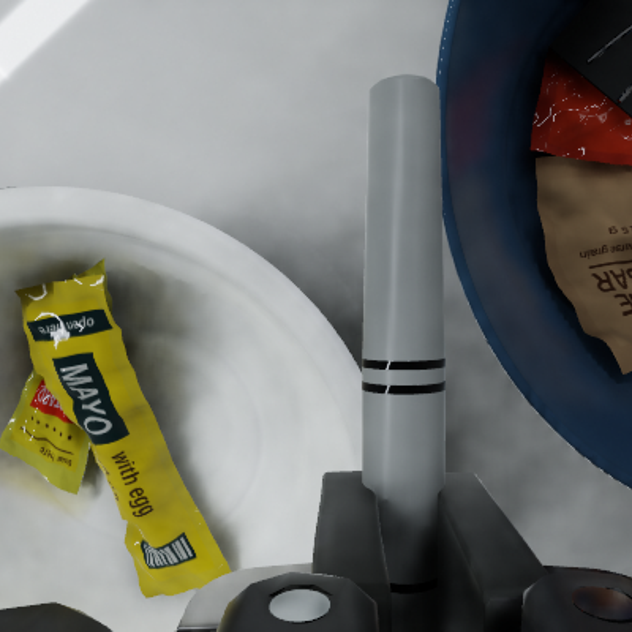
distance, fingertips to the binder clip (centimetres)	14
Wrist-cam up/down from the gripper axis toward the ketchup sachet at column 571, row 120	up
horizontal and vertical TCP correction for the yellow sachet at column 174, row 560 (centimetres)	left: 6, down: 5
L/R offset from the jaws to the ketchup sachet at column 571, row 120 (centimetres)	right: 5
